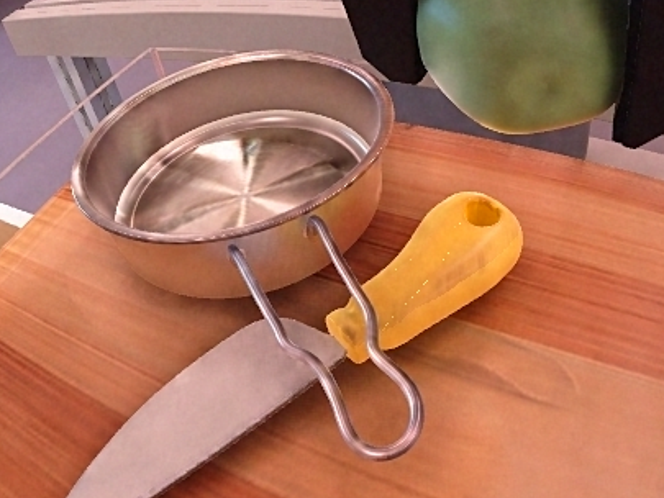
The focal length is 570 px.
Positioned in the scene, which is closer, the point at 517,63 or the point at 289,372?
the point at 517,63

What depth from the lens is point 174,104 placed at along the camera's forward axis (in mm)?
197

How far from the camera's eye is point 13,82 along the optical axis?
5.068 ft

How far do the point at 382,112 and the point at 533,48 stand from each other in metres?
0.083

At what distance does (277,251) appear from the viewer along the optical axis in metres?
0.143

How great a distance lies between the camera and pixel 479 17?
80 mm

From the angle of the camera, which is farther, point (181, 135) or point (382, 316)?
point (181, 135)

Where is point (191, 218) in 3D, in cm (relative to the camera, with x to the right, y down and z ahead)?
(-4.5, -1.0, 17.9)

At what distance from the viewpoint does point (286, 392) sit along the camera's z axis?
12.6 cm

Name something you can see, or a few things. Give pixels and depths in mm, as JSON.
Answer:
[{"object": "knife", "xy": [225, 377], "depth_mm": 131}, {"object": "green toy pear", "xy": [520, 9], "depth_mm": 77}, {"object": "silver metal pan", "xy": [197, 200], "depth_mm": 185}]

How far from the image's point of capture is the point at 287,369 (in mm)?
130

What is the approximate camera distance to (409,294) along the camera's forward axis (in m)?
0.131

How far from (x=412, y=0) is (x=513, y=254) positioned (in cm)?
7.3

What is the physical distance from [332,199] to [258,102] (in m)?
0.087

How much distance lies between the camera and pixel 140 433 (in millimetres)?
124

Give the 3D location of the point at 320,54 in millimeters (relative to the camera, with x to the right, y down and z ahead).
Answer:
(-3, -66, 188)

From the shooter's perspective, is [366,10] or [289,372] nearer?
[366,10]

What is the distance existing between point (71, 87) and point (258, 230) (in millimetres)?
479
